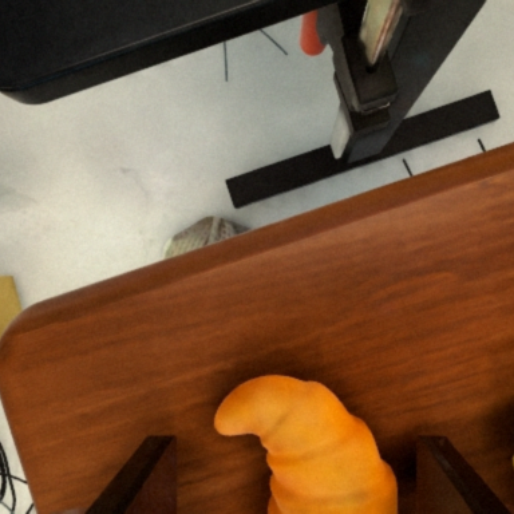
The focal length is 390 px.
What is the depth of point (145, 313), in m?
0.11
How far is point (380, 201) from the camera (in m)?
0.11
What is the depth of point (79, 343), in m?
0.11
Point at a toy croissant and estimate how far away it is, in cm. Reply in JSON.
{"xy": [335, 462], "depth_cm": 8.7}
